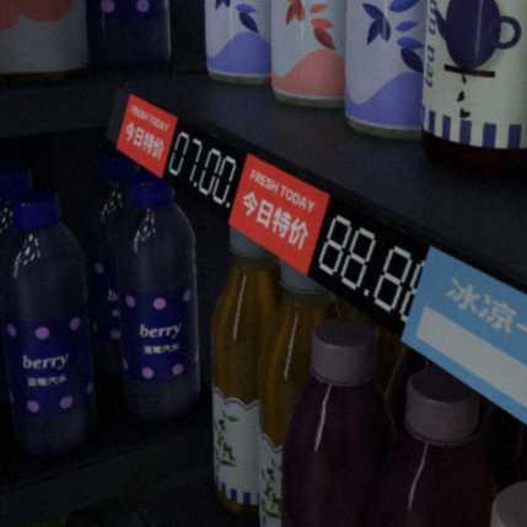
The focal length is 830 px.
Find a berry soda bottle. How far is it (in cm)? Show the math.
Location: (157, 383)
Edges: (118, 296), (196, 293)
Apparent size = √((196 - 118)² + (296 - 293)²) = 78 px
True size ≈ 6.4 cm
Depth = focal length × true size / apparent size = 830 × 6.4 / 78 = 68.1 cm
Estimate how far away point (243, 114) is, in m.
0.415
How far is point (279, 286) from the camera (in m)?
0.525
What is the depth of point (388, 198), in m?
0.301
